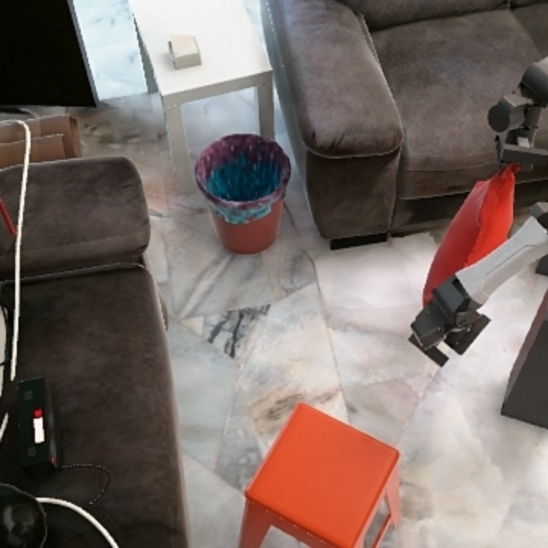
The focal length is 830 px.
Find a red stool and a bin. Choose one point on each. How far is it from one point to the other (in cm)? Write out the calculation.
Red stool: at (323, 458), depth ≈ 174.5 cm
Bin: at (248, 242), depth ≈ 256.2 cm
Offset in the image plane ≈ 51.1 cm
Depth offset = 256.2 - 174.5 = 81.7 cm
Straight-line distance = √(offset in the image plane² + depth offset²) = √(51.1² + 81.7²) = 96.4 cm
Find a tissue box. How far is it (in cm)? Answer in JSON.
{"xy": [184, 54], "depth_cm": 242.9}
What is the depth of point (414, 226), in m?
2.663
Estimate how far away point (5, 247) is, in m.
1.993
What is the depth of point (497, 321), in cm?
244.9
